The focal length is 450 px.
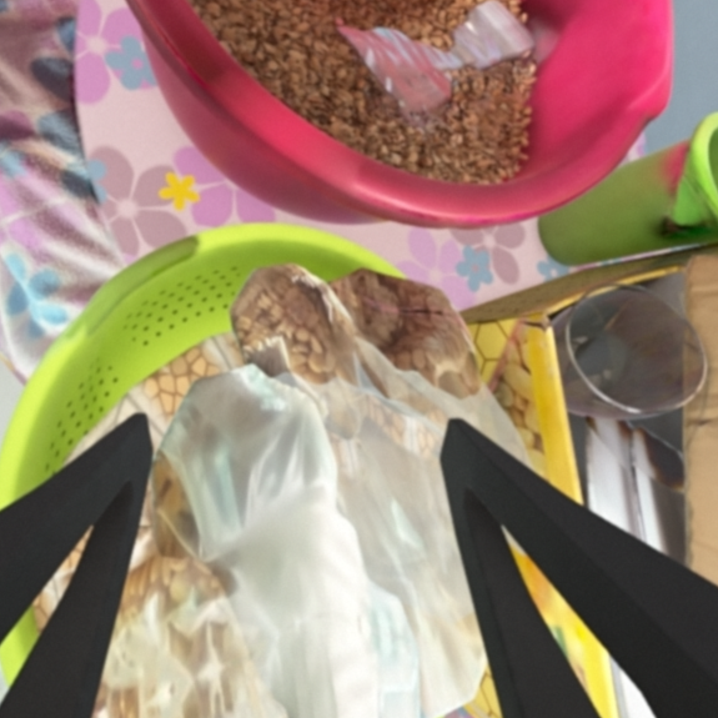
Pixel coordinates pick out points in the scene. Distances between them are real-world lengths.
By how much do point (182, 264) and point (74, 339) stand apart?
75 mm

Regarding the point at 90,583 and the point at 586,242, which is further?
the point at 586,242

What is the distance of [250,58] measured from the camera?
22.8 cm

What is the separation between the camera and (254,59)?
9.20 inches

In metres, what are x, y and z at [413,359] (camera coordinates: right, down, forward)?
(0.026, -0.004, 0.278)

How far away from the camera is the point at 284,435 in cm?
19.3

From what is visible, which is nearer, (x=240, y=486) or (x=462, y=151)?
(x=240, y=486)

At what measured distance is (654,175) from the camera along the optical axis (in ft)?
1.480

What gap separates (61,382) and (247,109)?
6.94 inches

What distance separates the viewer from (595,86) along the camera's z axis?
0.366 m

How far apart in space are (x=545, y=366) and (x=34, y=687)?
31.8 cm

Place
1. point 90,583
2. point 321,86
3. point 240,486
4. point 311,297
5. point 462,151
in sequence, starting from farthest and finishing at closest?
point 462,151 > point 321,86 > point 311,297 > point 240,486 > point 90,583

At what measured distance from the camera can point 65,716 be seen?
76mm

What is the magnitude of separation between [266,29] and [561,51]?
0.275 m

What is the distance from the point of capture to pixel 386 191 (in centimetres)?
23.3

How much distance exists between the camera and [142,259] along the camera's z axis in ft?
0.778

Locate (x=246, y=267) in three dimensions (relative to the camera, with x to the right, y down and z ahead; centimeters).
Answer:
(-8.5, -6.8, 31.0)
